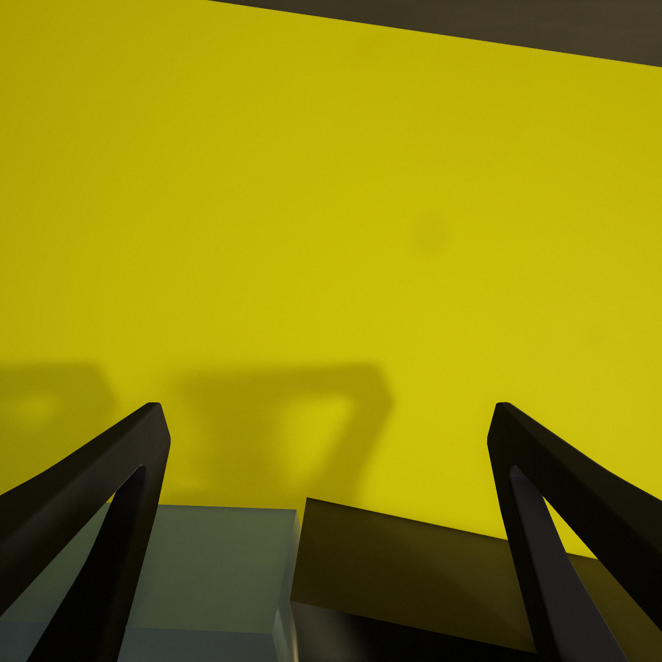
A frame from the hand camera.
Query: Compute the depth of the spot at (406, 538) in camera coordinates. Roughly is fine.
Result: 0.14 m
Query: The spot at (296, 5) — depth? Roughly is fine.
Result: 0.24 m
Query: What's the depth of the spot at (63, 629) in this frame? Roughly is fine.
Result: 0.09 m
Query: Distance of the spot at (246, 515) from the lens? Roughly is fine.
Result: 0.14 m
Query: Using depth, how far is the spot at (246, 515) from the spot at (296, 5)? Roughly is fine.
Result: 0.25 m
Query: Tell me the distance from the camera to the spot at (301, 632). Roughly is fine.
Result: 0.10 m
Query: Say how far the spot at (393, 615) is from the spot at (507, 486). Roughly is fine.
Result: 0.04 m
